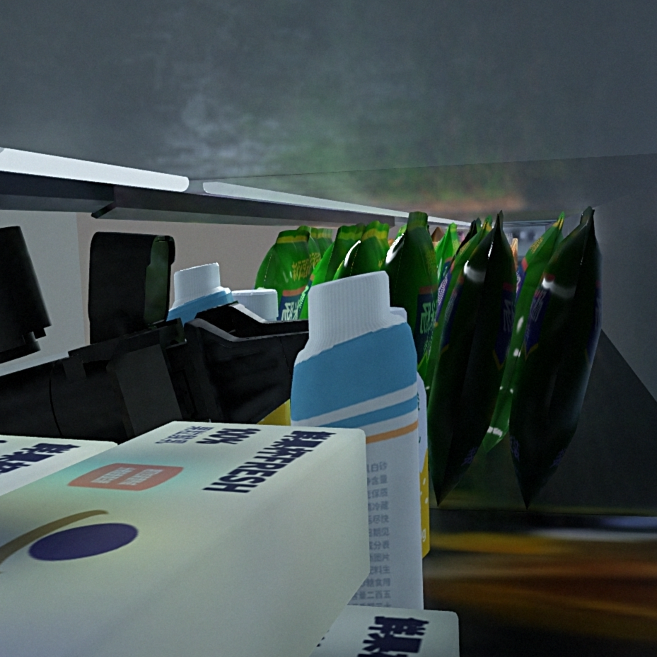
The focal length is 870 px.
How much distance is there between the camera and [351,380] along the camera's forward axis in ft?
1.031

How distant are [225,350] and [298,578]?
0.182m

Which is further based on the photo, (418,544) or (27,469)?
(418,544)

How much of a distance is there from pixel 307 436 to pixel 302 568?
5.9 centimetres

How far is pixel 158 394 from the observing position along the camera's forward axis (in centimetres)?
36.4

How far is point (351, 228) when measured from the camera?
72.0 centimetres

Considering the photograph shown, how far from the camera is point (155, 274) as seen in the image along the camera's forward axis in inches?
17.73

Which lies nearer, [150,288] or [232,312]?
[150,288]

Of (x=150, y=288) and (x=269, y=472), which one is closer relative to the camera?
(x=269, y=472)

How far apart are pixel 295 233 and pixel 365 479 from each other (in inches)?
18.71

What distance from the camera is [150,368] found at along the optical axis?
0.363 meters

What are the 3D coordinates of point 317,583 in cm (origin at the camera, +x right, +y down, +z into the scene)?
(-0.3, 7.3, 24.9)

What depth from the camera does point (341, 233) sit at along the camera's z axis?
0.690m

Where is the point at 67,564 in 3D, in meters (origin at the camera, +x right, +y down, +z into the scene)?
(-0.054, 0.048, 0.178)

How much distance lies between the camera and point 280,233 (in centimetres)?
70.7

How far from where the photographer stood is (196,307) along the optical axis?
57.8 cm

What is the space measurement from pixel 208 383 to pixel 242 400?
24mm

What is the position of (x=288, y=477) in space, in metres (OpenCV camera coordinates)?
(-0.011, 0.041, 0.239)

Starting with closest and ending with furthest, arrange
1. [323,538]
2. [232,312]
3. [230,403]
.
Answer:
[323,538] → [230,403] → [232,312]

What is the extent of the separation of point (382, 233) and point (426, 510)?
0.252 meters

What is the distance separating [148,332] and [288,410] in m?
0.302

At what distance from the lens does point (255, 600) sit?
0.207m

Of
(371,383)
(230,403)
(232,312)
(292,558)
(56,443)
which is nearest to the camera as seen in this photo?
(292,558)
